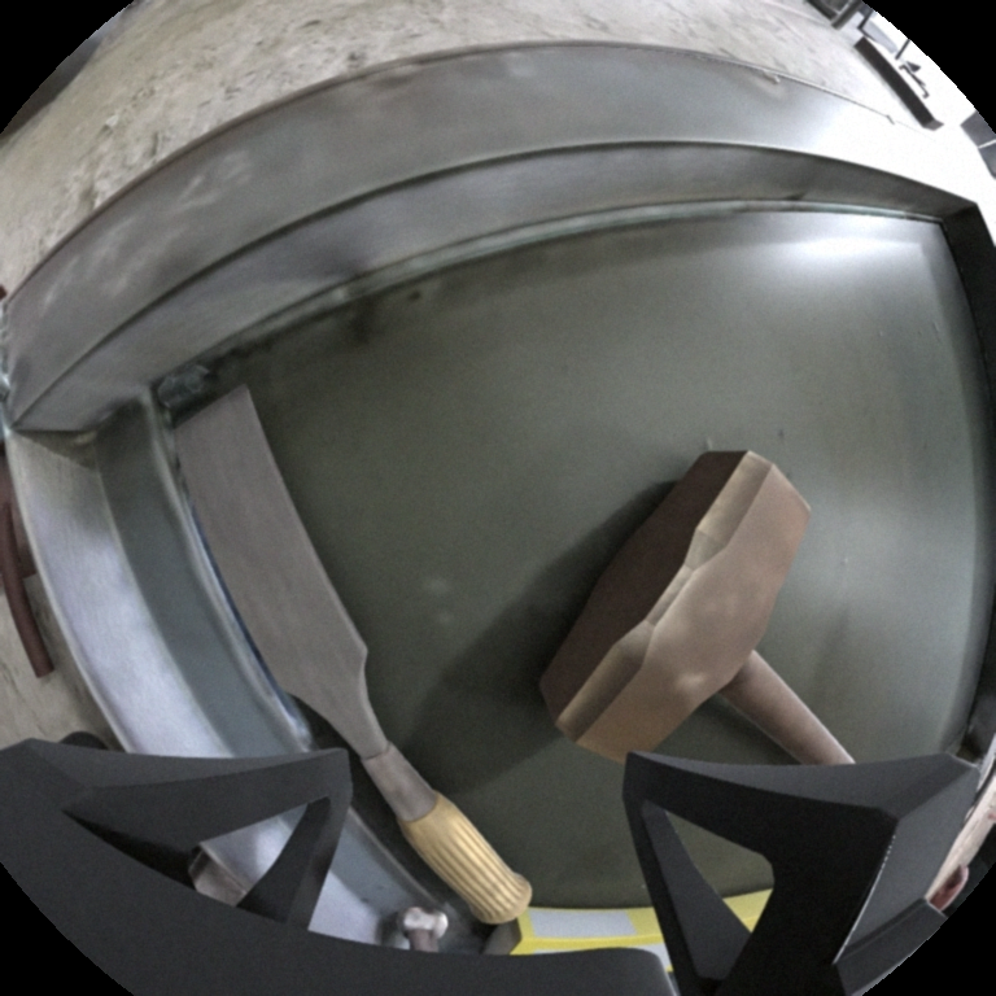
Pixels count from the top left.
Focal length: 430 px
Would the gripper have to move left or right to meet the brown hammer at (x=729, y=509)? Answer: right
Align with the wooden handled steel chisel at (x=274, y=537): left or right? Answer: left
What two moves in the plane normal to the approach direction would put the TCP in line with the spot at (x=723, y=308)? Give it in millimeters. Answer: right 95 millimetres, up 150 millimetres
how should u move the fingers to reach the spot at (x=534, y=265) (side, height, depth)
Give it in millimeters. Answer: right 16 millimetres, up 154 millimetres, forward 36 millimetres
